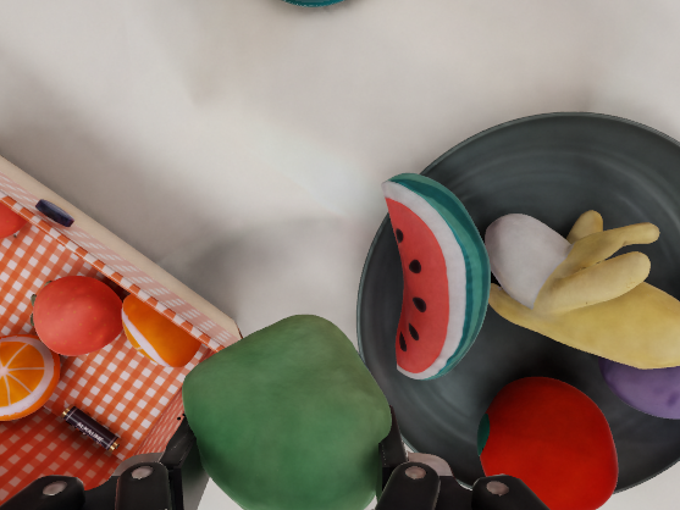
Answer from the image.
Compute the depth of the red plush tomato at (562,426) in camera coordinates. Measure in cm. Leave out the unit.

27.4

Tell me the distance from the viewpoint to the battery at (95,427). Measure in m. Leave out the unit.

0.339

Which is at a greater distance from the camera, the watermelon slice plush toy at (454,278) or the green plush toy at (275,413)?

watermelon slice plush toy

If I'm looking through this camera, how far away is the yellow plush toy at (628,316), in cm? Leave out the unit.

25.4

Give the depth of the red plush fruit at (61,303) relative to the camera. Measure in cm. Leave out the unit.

29.2

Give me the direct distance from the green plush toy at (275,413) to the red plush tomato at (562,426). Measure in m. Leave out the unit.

0.206

